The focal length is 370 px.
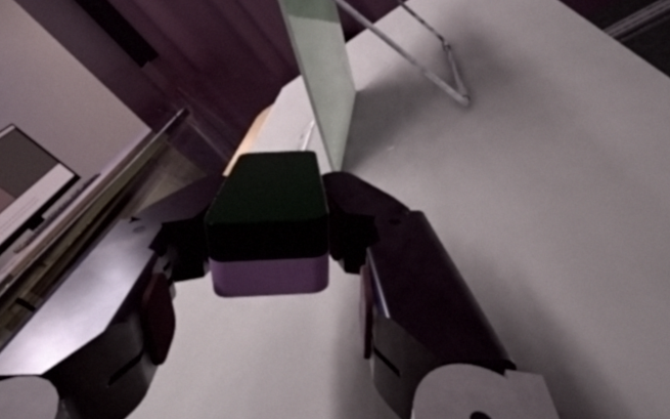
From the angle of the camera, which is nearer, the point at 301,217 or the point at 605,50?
the point at 301,217

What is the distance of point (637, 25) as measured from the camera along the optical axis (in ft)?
3.902

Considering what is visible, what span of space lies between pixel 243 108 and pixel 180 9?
538 mm

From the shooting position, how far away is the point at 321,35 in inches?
14.80

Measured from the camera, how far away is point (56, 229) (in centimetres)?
116.0

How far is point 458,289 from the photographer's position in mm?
122

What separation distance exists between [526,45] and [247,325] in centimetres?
35.6

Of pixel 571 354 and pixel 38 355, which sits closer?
pixel 38 355

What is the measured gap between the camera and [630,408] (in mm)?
147

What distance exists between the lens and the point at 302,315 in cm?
28.4

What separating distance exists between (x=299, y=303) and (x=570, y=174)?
0.661 feet

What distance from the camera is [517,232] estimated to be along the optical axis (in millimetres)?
221

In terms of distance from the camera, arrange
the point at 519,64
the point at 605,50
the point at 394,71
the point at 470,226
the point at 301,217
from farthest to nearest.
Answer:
1. the point at 394,71
2. the point at 519,64
3. the point at 605,50
4. the point at 470,226
5. the point at 301,217

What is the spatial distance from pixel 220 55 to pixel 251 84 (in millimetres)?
199

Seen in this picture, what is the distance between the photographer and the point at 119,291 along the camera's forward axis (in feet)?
0.389

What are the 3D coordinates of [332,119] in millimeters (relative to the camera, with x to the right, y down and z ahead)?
(-4, -98, 391)

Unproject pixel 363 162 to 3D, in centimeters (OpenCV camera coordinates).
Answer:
(2.8, -5.1, 38.4)

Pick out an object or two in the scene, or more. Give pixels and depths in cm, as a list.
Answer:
- whiteboard eraser (286, 201): 15.6 cm
